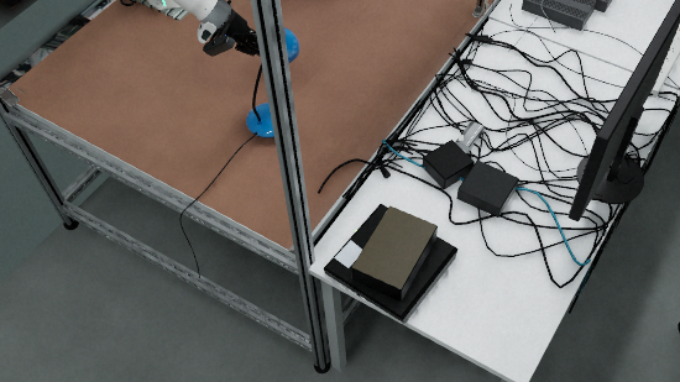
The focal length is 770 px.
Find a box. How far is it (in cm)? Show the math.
Location: (380, 260)
Edges: (373, 289), (414, 216)
Apparent span = √((414 - 373)² + (289 - 216)²) = 84 px
Real span ≈ 23.7 cm
Depth = focal length · real span / apparent span = 770 · 23.7 / 84 = 217.2 cm
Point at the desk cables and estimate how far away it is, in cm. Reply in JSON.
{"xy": [592, 124], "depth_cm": 245.4}
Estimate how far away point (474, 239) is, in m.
2.236
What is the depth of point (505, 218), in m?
2.260
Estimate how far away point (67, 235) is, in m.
3.167
